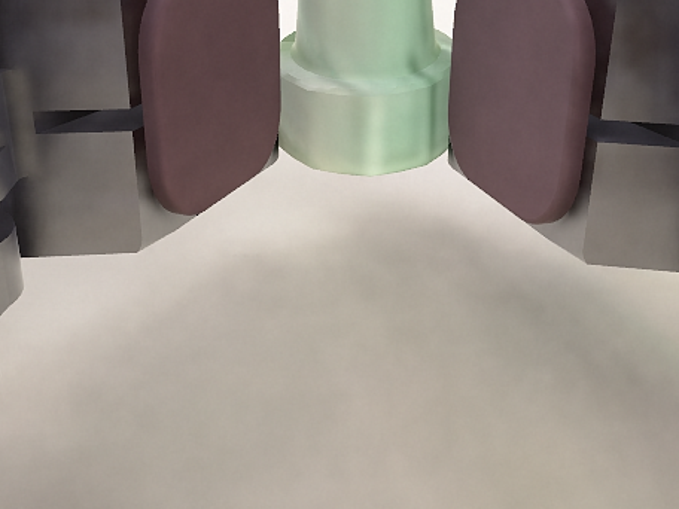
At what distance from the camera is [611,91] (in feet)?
0.328

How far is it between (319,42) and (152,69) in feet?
0.125

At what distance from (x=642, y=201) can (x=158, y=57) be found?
0.187ft

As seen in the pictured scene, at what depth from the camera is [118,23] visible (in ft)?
0.325

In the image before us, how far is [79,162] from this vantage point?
105 mm

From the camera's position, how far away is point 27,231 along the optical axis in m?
0.108

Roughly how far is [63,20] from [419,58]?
5.6 cm

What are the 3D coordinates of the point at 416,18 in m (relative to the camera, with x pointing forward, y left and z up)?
(0.133, -0.011, 0.034)

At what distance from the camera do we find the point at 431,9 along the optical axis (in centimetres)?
13.7

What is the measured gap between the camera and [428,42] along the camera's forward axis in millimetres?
137

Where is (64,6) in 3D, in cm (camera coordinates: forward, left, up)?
(9.8, 2.9, 2.6)

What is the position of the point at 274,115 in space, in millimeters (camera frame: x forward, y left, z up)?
(132, 9, 20)

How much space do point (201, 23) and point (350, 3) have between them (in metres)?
0.028

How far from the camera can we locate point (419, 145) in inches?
5.46

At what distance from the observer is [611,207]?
10.5cm

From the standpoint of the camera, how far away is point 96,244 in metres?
0.109

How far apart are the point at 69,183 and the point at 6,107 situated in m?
0.011

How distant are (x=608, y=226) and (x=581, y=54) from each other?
20 mm
